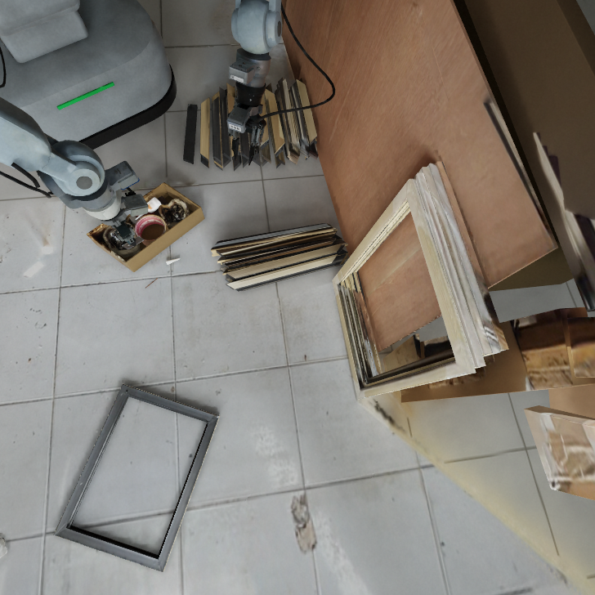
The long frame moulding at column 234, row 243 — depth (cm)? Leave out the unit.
103.4
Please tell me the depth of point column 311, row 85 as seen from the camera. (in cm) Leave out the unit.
117.5
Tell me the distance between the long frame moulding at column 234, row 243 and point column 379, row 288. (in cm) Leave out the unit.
42.2
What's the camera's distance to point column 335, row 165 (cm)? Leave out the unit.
109.6
